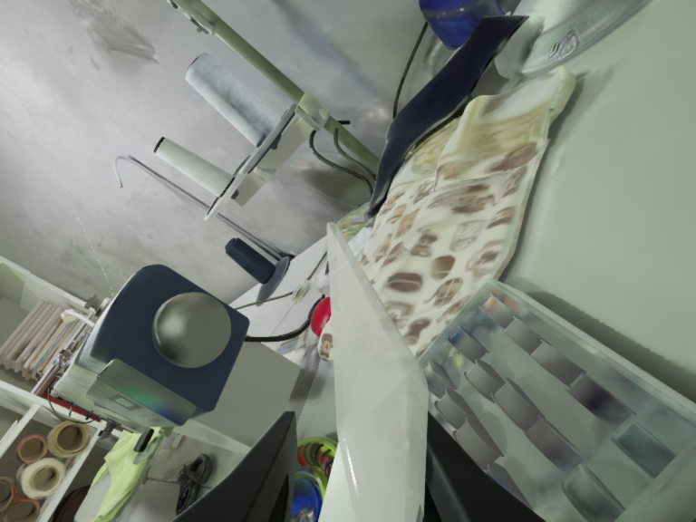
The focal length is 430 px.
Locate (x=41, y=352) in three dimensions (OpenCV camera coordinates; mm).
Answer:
(-922, 277, 1284)

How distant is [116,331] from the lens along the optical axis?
14.37 inches

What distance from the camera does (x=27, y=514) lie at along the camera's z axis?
1191 millimetres

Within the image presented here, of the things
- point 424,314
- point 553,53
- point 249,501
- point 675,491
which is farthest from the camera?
point 553,53

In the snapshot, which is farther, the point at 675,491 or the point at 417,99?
the point at 417,99

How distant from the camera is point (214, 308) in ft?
1.293

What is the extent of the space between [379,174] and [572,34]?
0.193 metres

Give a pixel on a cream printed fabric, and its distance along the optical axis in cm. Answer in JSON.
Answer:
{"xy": [518, 121], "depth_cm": 29.4}

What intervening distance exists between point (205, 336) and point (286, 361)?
159 millimetres

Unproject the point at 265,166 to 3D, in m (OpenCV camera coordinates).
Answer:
(-0.112, -0.129, 0.583)

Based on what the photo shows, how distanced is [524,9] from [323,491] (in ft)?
1.413

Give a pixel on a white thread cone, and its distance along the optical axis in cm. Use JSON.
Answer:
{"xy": [256, 128], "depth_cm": 52.8}

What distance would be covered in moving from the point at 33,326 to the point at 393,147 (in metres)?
1.398

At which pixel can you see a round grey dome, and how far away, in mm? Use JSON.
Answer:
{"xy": [198, 333], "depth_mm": 378}

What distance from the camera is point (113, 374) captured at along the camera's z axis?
350 millimetres

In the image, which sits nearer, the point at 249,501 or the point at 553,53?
the point at 249,501

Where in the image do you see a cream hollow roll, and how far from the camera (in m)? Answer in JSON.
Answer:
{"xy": [48, 479], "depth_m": 1.208}

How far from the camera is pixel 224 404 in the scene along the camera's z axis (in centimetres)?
45.9

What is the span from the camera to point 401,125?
0.433m

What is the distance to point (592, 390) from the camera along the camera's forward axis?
5.50 inches

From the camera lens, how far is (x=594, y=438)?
0.467 ft
